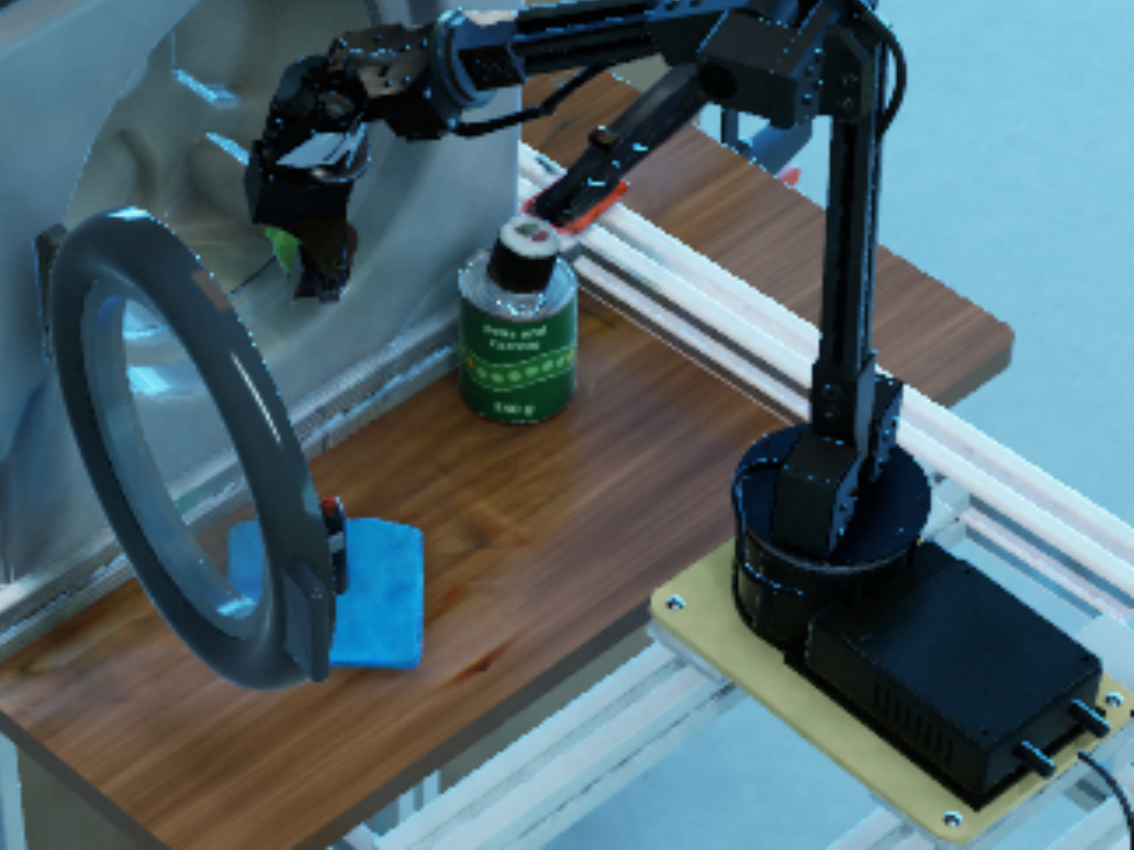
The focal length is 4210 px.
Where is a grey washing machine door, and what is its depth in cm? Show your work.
Pixel: (117, 292)
Edges: (86, 217), (294, 685)
Size in pixels = √((294 - 86)² + (685 - 217)²) = 512 px
Real size ≈ 24.2 cm
Depth = focal length · real size / size in pixels = 4210 · 24.2 / 512 = 199.0 cm
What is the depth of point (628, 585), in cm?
226.0
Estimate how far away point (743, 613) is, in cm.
216.2
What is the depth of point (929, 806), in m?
2.075
